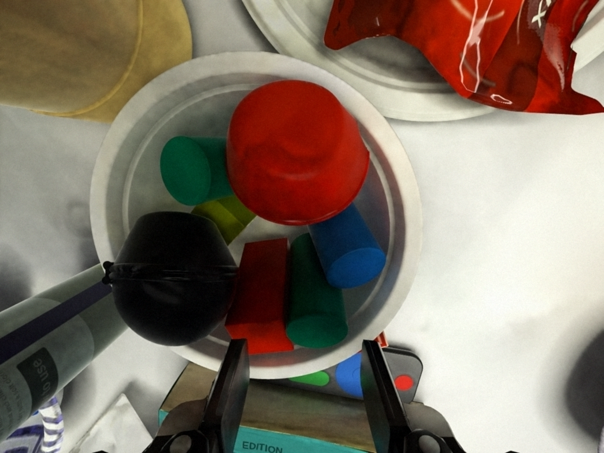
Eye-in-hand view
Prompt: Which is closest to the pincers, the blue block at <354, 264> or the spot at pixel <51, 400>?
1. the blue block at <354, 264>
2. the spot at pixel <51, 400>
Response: 1.

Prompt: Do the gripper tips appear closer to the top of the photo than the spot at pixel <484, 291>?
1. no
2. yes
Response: 1.

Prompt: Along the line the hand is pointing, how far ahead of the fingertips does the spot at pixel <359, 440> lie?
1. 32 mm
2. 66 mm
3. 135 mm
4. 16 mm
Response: 1.

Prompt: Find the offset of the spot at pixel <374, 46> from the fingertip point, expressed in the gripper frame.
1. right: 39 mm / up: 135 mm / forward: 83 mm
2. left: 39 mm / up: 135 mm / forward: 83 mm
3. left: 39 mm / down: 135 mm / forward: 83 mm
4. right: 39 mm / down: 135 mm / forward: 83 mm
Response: 1.

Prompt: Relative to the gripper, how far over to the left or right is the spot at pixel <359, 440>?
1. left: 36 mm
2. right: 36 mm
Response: 2.

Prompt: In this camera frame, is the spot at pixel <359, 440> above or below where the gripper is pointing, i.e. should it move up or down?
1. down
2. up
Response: 1.

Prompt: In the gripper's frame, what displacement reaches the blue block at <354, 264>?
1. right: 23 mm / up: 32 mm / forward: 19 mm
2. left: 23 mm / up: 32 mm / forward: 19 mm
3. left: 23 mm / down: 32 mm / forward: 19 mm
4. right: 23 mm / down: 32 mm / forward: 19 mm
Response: 1.

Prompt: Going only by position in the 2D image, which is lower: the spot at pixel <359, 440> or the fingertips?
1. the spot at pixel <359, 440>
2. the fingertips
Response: 1.

